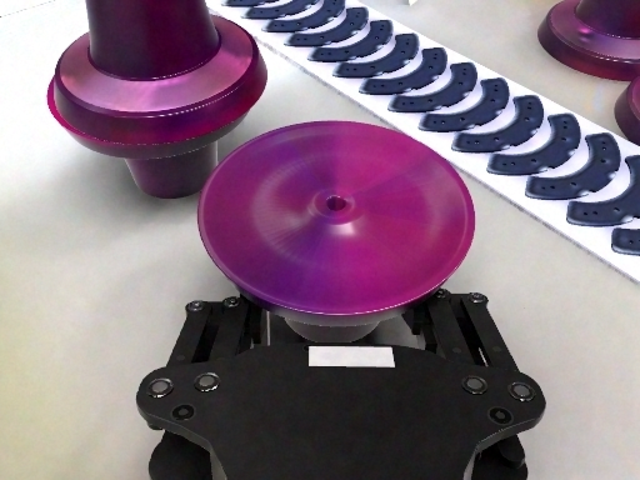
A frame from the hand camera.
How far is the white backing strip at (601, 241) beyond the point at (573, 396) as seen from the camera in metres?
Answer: 0.042 meters
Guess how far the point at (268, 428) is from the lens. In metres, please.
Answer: 0.126 meters
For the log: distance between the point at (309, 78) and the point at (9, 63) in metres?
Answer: 0.162 meters
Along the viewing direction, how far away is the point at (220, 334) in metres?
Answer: 0.165 meters
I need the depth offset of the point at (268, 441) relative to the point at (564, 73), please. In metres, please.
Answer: -0.197 meters
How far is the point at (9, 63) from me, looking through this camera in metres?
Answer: 0.328 meters
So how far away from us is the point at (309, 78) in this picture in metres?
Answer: 0.317 meters
